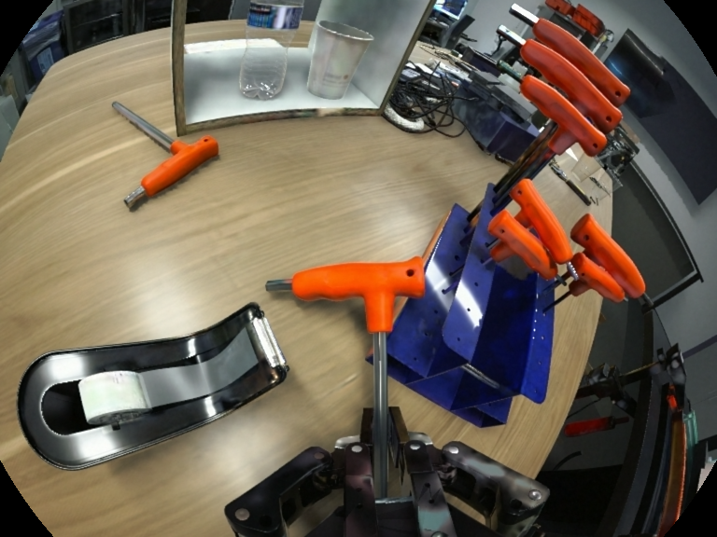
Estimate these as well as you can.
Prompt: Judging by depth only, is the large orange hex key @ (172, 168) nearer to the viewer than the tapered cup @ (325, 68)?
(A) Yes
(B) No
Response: (A)

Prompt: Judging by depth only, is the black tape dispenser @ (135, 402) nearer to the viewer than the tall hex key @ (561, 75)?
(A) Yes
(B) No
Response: (A)

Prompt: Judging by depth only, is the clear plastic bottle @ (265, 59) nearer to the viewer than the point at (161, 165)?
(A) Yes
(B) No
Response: (B)

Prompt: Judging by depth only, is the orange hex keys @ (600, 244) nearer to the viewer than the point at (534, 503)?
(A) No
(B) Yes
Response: (A)

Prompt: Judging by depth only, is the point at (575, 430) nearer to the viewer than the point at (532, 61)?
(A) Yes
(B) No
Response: (B)

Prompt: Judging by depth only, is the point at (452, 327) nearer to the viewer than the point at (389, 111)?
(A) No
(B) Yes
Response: (B)

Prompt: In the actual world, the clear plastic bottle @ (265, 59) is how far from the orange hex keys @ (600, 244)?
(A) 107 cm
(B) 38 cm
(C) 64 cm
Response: (B)

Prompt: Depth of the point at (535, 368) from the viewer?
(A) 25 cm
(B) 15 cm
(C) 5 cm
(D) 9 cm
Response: (B)

